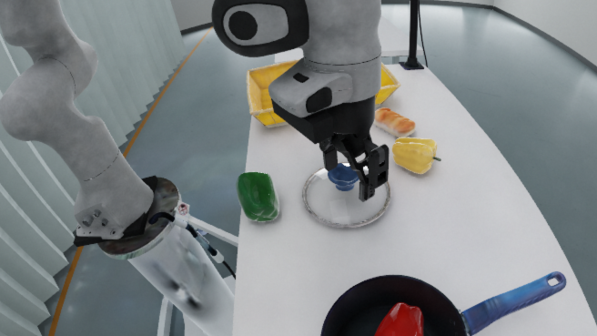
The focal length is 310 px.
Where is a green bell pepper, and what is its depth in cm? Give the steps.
Pixel: (263, 204)
Opposite edges: (253, 171), (262, 222)
Size in pixels = √((262 − 253)² + (222 − 171)²) = 52 px
Real size ≈ 9.3 cm
Depth = focal length × real size ÷ size in pixels = 310 × 9.3 ÷ 52 = 55.4 cm
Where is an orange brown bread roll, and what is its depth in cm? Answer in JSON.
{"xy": [393, 126], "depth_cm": 67.2}
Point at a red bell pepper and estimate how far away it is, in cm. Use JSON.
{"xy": [394, 330], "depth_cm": 34.1}
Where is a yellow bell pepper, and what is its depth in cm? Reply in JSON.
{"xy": [415, 158], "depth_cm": 56.1}
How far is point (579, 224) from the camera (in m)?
1.25
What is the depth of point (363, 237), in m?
0.52
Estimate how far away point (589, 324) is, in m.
0.33
